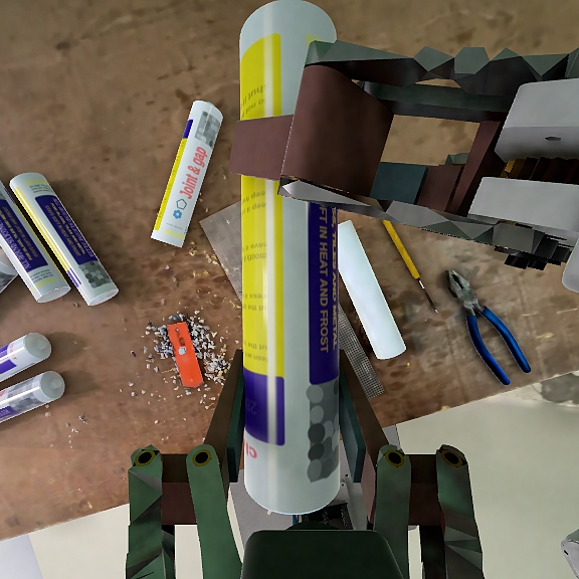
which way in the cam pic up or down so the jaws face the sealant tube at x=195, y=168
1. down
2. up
2.
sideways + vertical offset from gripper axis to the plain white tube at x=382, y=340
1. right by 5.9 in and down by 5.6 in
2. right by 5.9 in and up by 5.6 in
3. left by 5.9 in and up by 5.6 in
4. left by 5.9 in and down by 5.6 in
1.
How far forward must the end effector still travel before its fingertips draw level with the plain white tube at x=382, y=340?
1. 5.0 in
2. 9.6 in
2.
